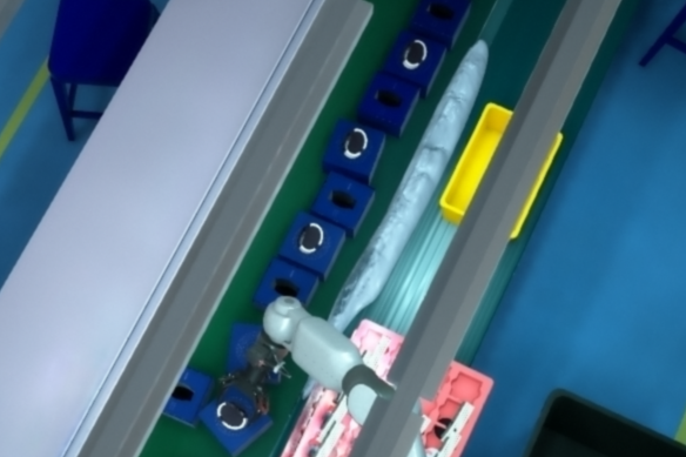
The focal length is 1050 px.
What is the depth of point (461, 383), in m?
2.407
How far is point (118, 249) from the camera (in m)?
2.683
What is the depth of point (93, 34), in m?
3.273
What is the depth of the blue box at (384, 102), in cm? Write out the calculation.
Physical size ≈ 13.1 cm
Edges: (364, 94), (411, 113)
Size in the image = √((411 - 364)² + (113 - 94)²) = 51 px
Distance from the camera = focal length × physical size / size in the image = 1050 × 13.1 / 51 = 269.7 cm
